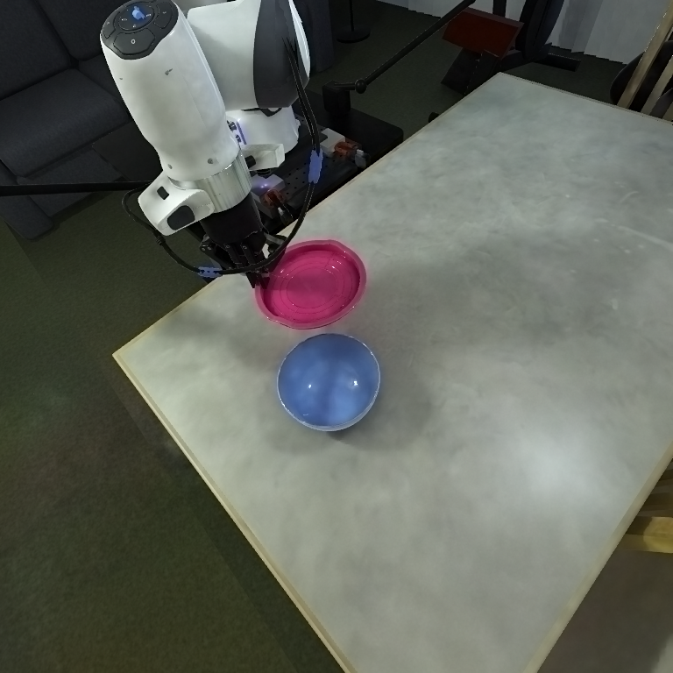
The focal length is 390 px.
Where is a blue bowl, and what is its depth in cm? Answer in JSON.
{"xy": [306, 378], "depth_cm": 62.1}
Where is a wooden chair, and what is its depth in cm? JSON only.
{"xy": [668, 22], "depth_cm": 106.2}
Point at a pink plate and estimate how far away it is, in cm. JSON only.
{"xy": [308, 278], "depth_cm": 62.7}
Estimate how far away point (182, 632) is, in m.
1.108
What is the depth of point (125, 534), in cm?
126.6
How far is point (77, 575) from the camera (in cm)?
122.0
